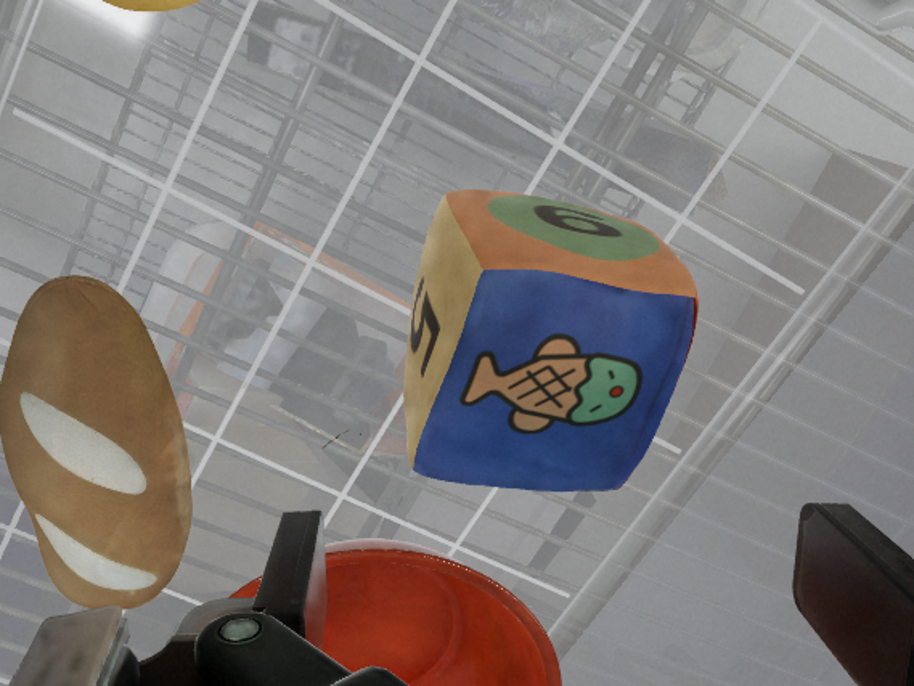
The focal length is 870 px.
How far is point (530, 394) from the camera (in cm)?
26.2
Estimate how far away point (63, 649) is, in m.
0.102
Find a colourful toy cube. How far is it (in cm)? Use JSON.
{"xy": [572, 396], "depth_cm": 26.6}
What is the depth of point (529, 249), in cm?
25.5
